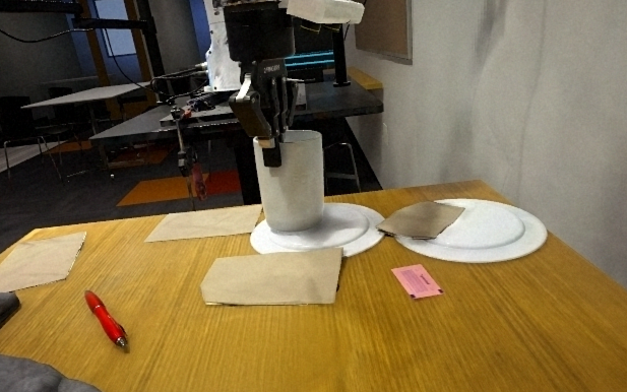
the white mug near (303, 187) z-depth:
540 millimetres.
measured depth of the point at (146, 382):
353 millimetres.
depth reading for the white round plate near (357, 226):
565 millimetres.
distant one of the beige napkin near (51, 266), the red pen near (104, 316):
The beige napkin.
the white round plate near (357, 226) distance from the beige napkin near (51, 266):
412 millimetres.
